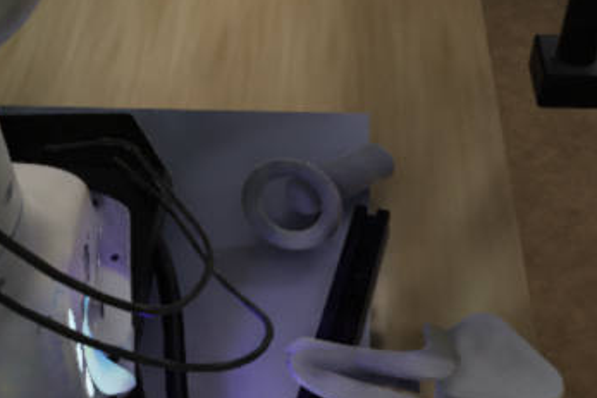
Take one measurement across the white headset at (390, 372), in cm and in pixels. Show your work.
Actual size: about 15.0 cm
Edges: (291, 372), (556, 372)
Apparent size = 556 - 291 = 265 px
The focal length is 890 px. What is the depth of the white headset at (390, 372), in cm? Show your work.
Distance = focal length * actual size / apparent size = 890 * 15.0 / 265 = 50.4 cm
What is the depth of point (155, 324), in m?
0.624
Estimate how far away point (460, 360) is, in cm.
51.3
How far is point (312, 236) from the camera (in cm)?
64.0
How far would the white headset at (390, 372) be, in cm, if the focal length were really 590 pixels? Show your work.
Distance = focal length * actual size / apparent size = 590 * 15.0 / 265 = 33.4 cm
